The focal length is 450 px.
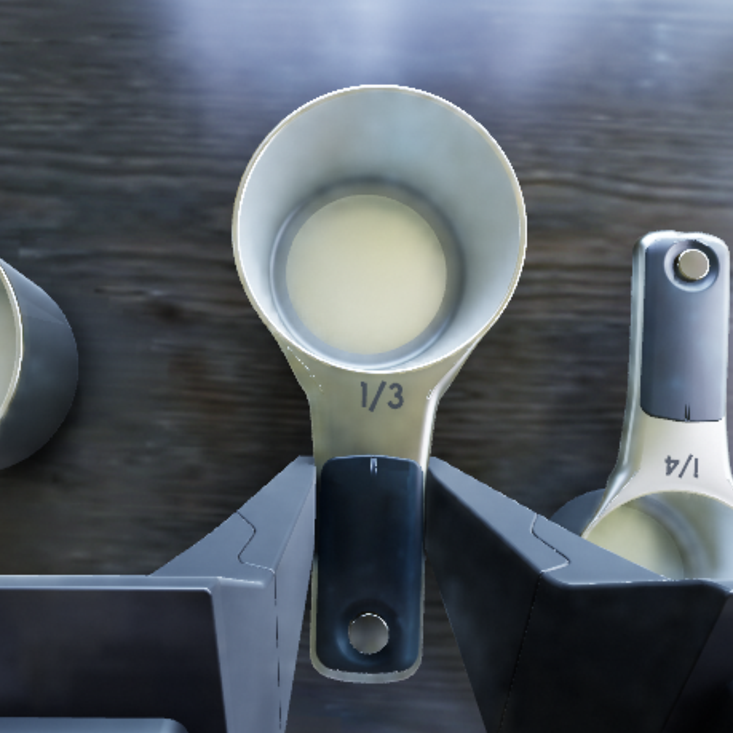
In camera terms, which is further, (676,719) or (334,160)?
(334,160)

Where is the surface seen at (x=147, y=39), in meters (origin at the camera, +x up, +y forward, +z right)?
(0.107, 0.158, -0.075)

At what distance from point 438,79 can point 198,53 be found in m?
0.080

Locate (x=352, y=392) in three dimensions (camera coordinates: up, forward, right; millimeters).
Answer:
(-7, 98, -4)

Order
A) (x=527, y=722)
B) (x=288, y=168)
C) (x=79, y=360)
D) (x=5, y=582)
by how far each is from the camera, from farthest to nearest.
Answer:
(x=79, y=360) → (x=288, y=168) → (x=527, y=722) → (x=5, y=582)

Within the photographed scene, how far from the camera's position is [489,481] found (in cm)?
14.5

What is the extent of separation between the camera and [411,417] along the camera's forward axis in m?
0.098

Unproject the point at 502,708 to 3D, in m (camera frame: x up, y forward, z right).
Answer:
(-0.053, 0.065, 0.021)

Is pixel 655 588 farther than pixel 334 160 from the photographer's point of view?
No

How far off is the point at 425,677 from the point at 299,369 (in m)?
0.108

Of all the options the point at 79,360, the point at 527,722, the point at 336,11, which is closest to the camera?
the point at 527,722

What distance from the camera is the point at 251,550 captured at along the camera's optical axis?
5.8 cm

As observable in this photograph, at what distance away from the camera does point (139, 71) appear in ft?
0.511

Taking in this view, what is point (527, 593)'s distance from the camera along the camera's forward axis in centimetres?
6.0

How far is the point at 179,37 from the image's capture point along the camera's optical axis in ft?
0.522

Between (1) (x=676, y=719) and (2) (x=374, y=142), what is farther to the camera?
(2) (x=374, y=142)

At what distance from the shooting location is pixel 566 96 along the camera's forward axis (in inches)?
6.71

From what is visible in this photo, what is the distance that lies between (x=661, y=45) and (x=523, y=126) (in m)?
0.055

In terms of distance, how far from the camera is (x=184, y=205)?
14.9cm

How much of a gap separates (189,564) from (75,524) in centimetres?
10.4

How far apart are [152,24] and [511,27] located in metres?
0.121

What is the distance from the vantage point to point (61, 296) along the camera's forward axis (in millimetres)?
139
